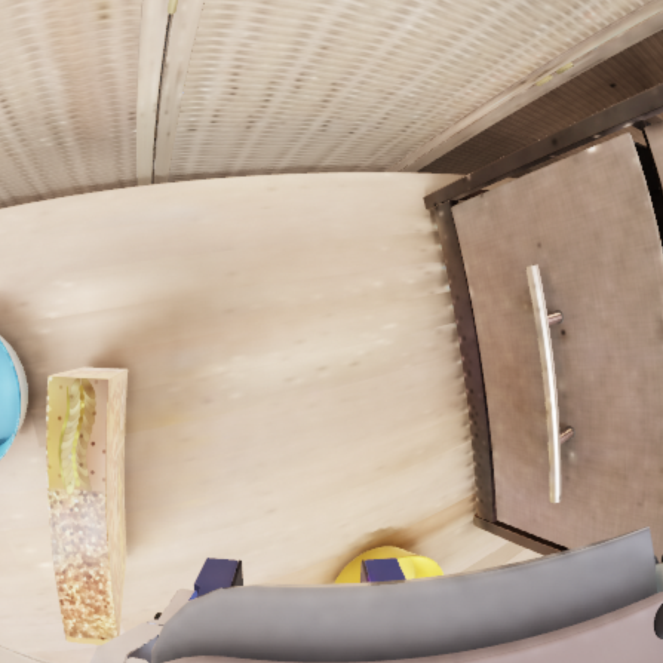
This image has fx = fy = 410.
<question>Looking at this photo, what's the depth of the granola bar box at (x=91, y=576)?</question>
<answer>The granola bar box at (x=91, y=576) sits about 169 mm away.</answer>
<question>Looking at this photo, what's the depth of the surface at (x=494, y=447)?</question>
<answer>The surface at (x=494, y=447) sits about 391 mm away.</answer>
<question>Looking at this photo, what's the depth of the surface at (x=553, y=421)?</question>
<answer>The surface at (x=553, y=421) sits about 286 mm away.</answer>
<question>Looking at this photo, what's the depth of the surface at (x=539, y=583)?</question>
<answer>The surface at (x=539, y=583) sits about 45 mm away.</answer>
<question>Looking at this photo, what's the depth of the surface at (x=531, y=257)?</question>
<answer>The surface at (x=531, y=257) sits about 312 mm away.</answer>
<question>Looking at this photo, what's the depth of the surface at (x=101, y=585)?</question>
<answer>The surface at (x=101, y=585) sits about 171 mm away.</answer>
